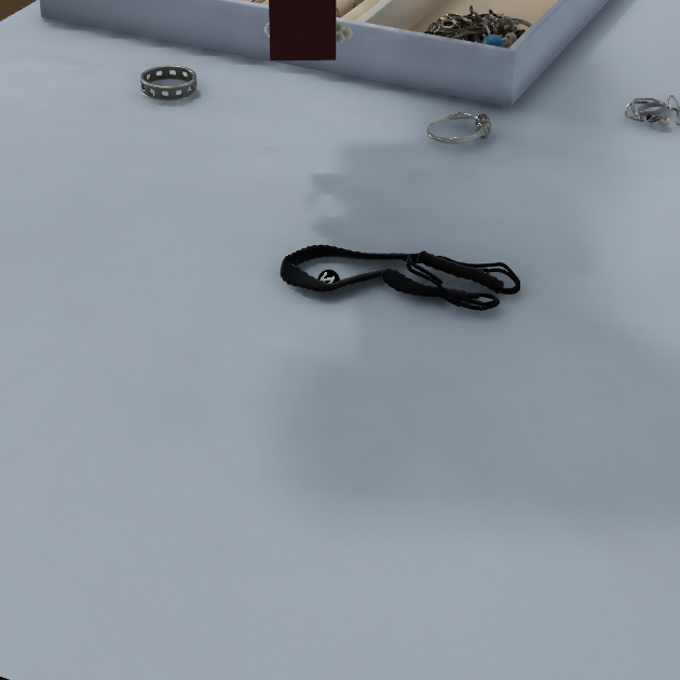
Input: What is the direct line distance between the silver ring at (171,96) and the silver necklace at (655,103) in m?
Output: About 0.189 meters
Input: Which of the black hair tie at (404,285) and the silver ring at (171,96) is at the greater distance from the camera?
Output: The silver ring
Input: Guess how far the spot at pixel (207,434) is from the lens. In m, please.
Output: About 0.518 meters
